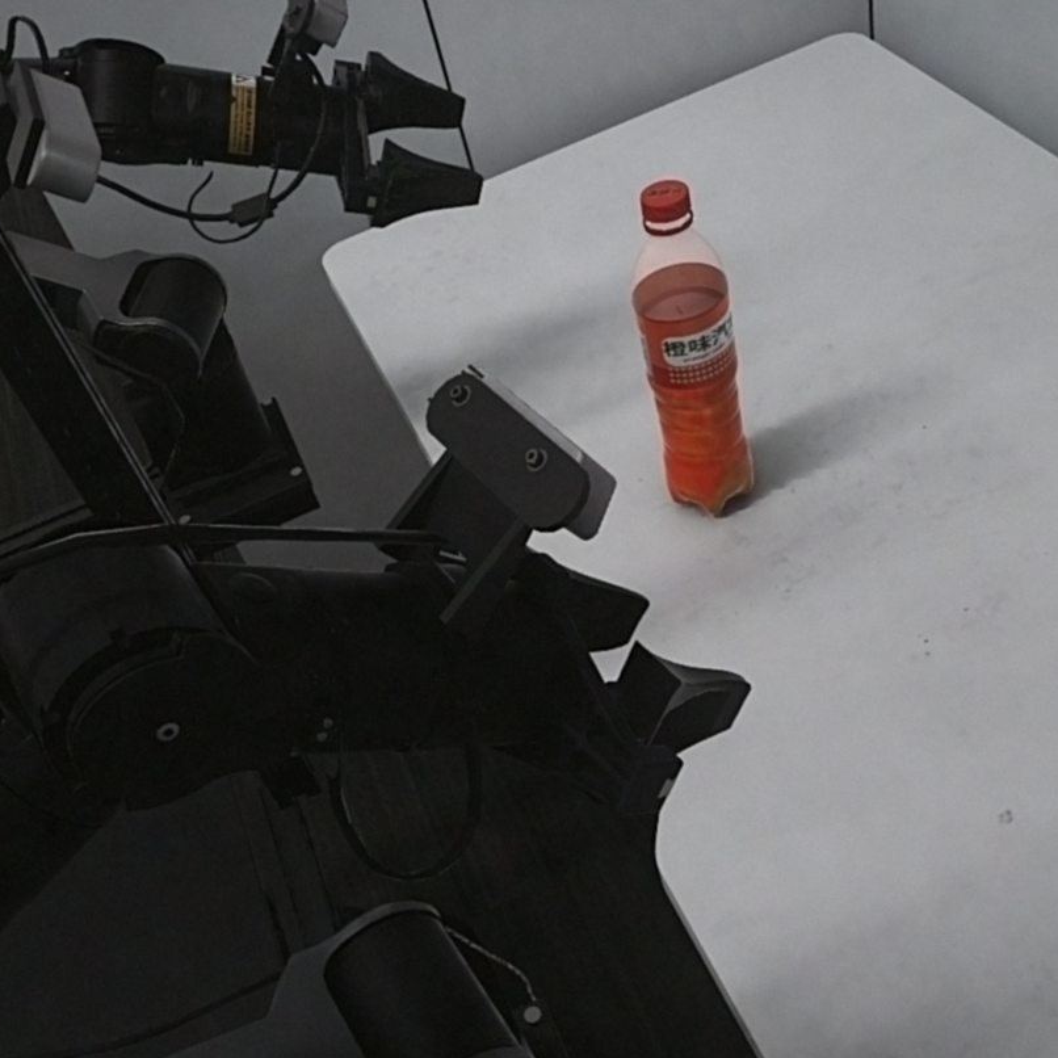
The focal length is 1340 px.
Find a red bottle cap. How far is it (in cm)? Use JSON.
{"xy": [675, 205], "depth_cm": 79.8}
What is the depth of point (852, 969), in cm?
71.8
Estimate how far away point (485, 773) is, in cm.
180.2
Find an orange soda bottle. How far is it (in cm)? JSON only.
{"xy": [704, 387], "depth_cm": 87.8}
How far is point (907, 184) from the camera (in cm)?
118.3
